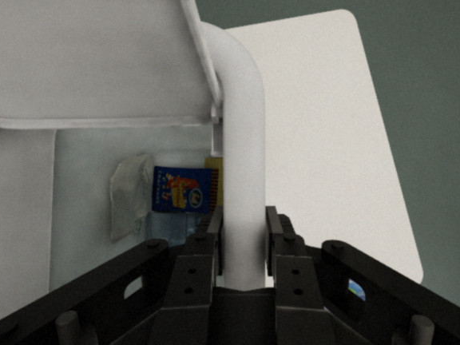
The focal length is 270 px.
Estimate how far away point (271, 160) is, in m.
0.507
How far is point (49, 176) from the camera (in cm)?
22.0
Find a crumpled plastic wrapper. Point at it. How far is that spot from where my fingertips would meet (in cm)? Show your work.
Where the fingertips would meet: pixel (245, 226), depth ≈ 15.1 cm
Crumpled plastic wrapper: pixel (138, 178), depth ≈ 39.1 cm
Forward = object depth - fingertip depth = 39.1 - 15.1 = 24.0 cm
Right of the fingertips ≈ -15.5 cm
Down from the fingertips ≈ -2.2 cm
Distance = √(forward² + right² + down²) = √(24.0² + (-15.5)² + (-2.2)²) = 28.7 cm
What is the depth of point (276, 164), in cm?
50.8
